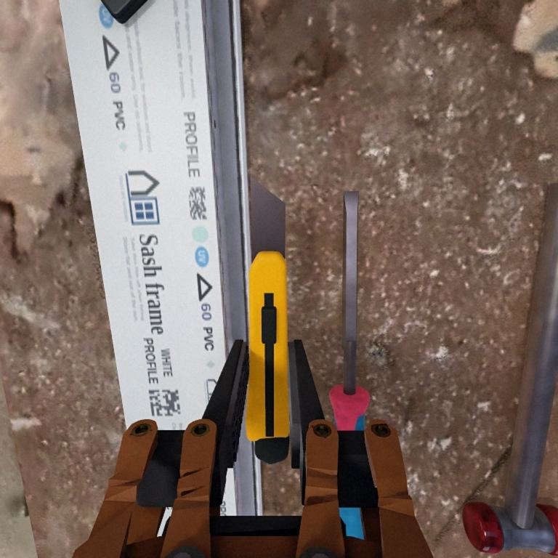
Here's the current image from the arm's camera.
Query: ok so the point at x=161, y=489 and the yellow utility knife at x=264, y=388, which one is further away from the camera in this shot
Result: yellow utility knife at x=264, y=388
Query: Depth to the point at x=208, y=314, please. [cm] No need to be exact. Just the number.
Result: 20
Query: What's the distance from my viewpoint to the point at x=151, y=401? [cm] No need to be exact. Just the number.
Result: 22
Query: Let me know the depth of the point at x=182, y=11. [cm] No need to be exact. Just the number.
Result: 16
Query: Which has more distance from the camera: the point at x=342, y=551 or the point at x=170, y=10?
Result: point at x=170, y=10
